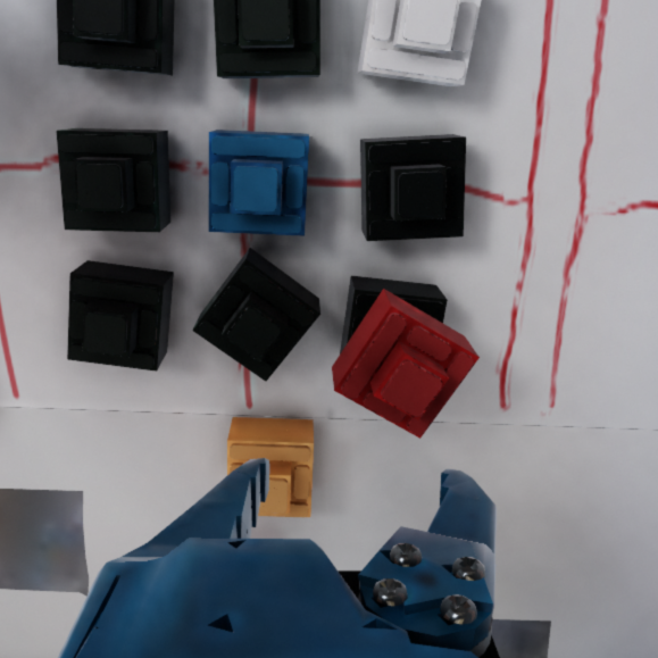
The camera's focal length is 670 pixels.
- What's the depth of the red block located at (380, 360) in this frame, in centimeters?
- 20.1 centimeters or so.
- In this picture, how far from the camera is the blue block located at (259, 169), in centimeters?
- Roughly 20.1 centimeters from the viewpoint.
- Based on this photo, what's the distance between pixel (632, 509) and the black block located at (259, 322), in centimeters?
- approx 17.8 centimeters
- Work out how far the black block located at (259, 322) is from the camera's viewpoint. Report lengths in centimeters.
- 21.7 centimeters, roughly.
